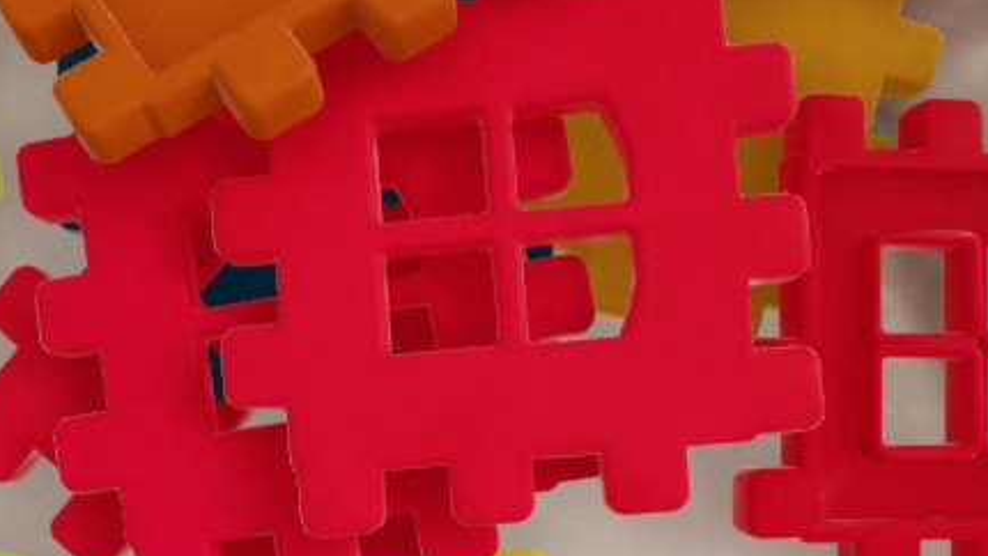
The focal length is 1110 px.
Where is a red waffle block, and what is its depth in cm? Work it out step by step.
Location: (701, 377)
Edges: (220, 255), (803, 202)
Size in the image = sqrt((803 - 220)^2 + (255 - 202)^2) = 585 px
Actual size ≈ 5.4 cm
Depth = focal length * actual size / size in the image = 1110 * 5.4 / 585 = 10.2 cm
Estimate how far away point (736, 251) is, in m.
0.102
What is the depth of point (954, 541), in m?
0.129
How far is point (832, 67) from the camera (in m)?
0.129
